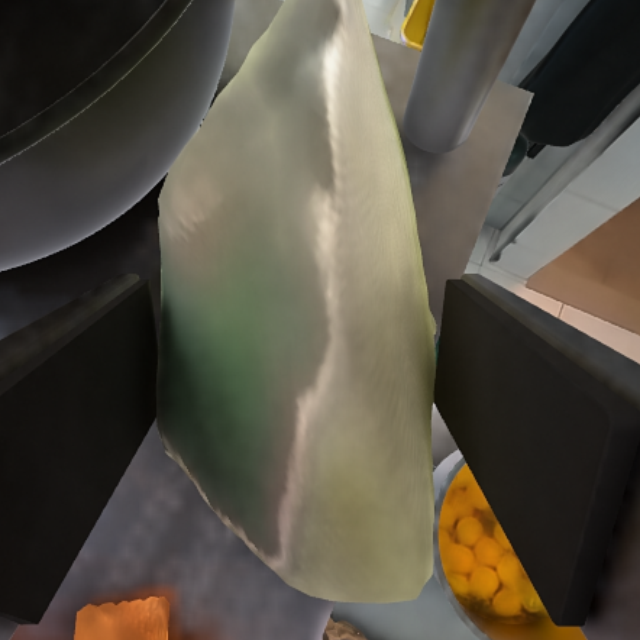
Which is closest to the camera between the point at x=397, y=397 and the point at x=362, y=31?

The point at x=397, y=397.

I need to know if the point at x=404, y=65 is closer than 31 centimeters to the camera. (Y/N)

Y.

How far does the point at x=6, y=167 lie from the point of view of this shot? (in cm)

~8.3 centimeters.

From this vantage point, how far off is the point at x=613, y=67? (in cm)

~80.3 centimeters.

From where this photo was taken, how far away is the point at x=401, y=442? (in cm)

~6.3 centimeters.

